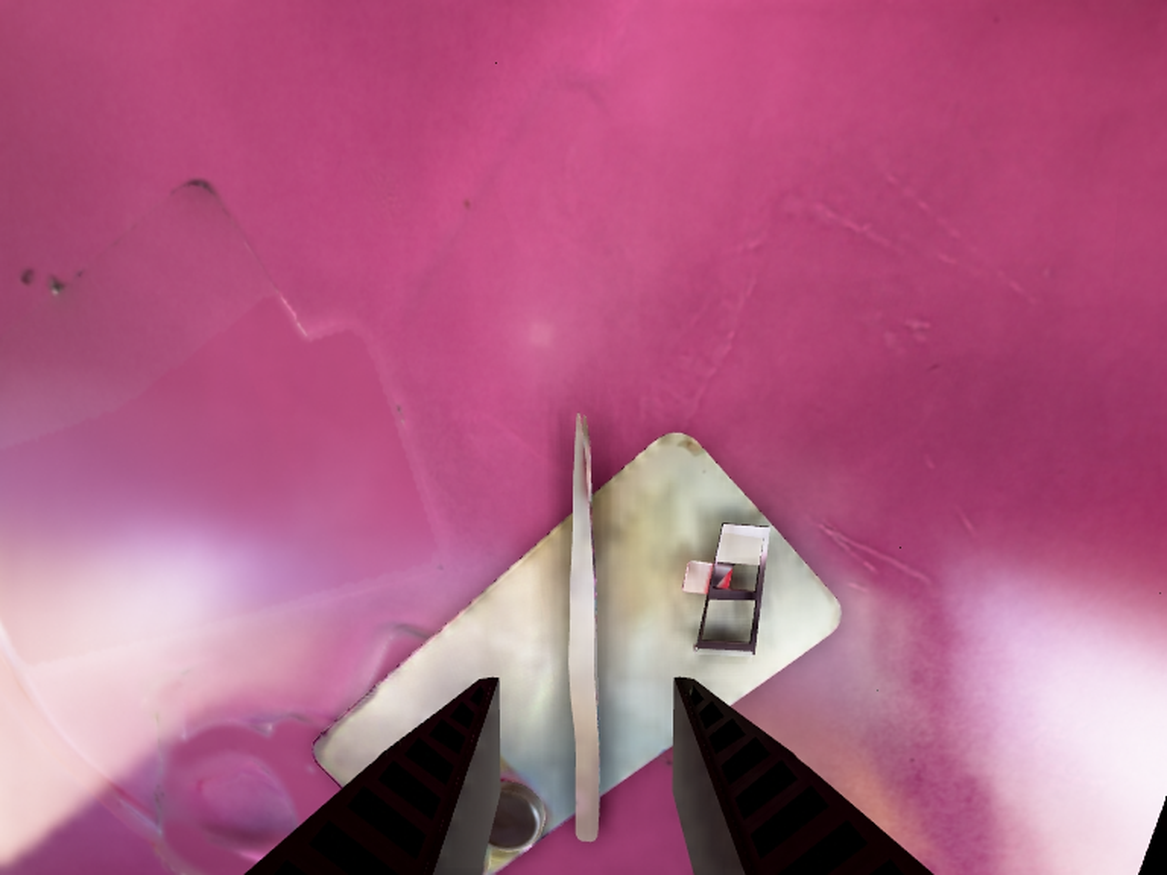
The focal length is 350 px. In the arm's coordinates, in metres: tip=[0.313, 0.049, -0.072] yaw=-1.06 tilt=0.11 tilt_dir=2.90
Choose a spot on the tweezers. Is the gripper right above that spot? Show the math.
Tweezers: pixel (585, 819)
Going straight down, the gripper lands at: (591, 661)
Gap right in the picture ≈ -0.002 m
Gap up in the picture ≈ -0.057 m
Picture right, in the arm's axes = (cos(yaw), sin(yaw)) = (cos(-1.06), sin(-1.06)) = (0.489, -0.872)
Picture up, in the arm's axes = (-sin(yaw), cos(yaw)) = (0.872, 0.489)
Move = gap right × picture right + gap up × picture up = -0.002 × (0.489, -0.872) + (-0.057) × (0.872, 0.489) = (-0.051, -0.026) m
Goal = tip + move = (0.313, 0.049) + (-0.051, -0.026) = (0.262, 0.023) m
Length of the move = √((-0.051)² + (-0.026)²) = 0.057 m
Lined up (within 0.02 m)? 0.057 ≥ 0.02, so no
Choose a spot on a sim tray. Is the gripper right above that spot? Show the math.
Sim tray: pixel (752, 547)
Going straight down, the gripper lands at: (591, 661)
Gap right in the picture ≈ 0.043 m
Gap up in the picture ≈ 0.034 m
Picture right, in the arm's axes = (cos(yaw), sin(yaw)) = (cos(-1.06), sin(-1.06)) = (0.489, -0.872)
Picture up, in the arm's axes = (-sin(yaw), cos(yaw)) = (0.872, 0.489)
Move = gap right × picture right + gap up × picture up = 0.043 × (0.489, -0.872) + 0.034 × (0.872, 0.489) = (0.051, -0.021) m
Goal = tip + move = (0.313, 0.049) + (0.051, -0.021) = (0.364, 0.028) m
Length of the move = √(0.051² + (-0.021)²) = 0.055 m
Lined up (within 0.02 m)? 0.055 ≥ 0.02, so no
